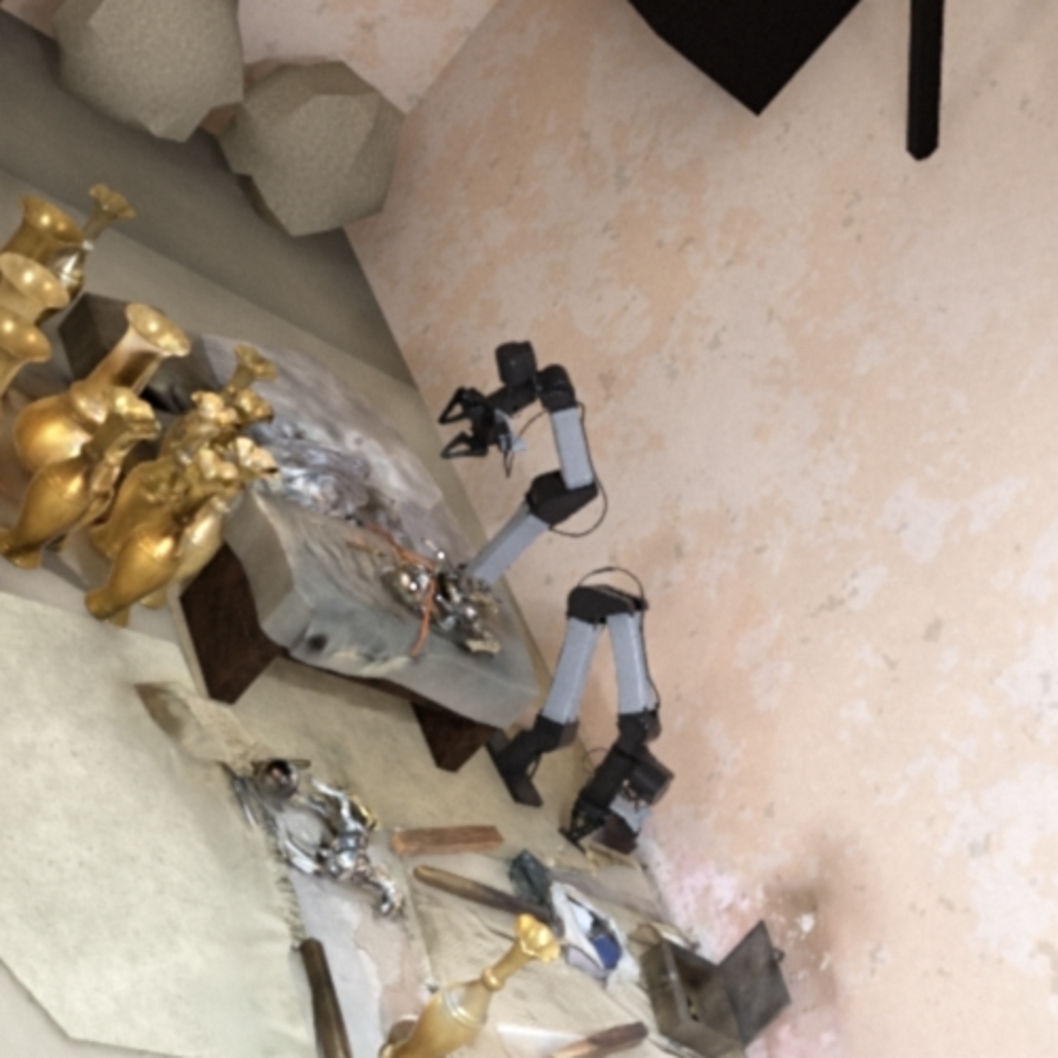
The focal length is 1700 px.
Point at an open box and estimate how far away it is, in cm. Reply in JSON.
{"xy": [722, 997], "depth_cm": 304.3}
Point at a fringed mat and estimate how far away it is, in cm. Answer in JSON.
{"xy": [161, 887], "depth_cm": 229.9}
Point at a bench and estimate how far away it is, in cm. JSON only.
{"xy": [238, 644], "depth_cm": 270.1}
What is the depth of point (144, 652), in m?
2.677
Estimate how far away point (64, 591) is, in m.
2.663
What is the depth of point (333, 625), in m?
2.687
